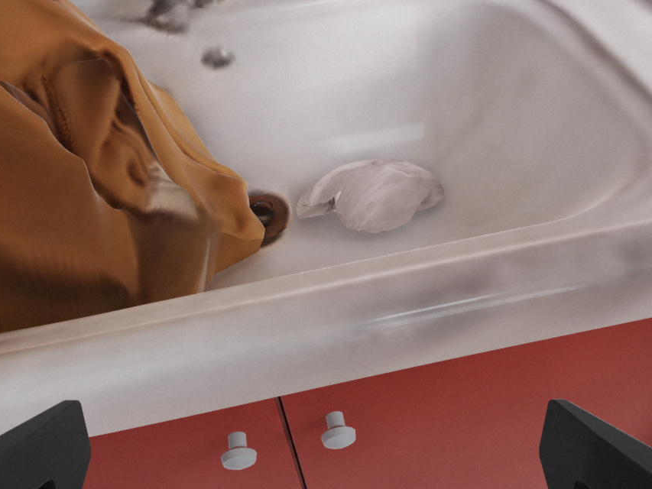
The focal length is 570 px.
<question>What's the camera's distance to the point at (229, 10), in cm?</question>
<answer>52.8</answer>
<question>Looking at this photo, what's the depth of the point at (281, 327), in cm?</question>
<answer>26.9</answer>
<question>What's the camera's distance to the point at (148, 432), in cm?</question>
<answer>36.2</answer>
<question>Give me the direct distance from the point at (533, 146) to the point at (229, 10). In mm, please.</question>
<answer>300</answer>
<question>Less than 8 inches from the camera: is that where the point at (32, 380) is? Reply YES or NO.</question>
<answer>NO</answer>
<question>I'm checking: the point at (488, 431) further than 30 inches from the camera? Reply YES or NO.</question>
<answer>NO</answer>
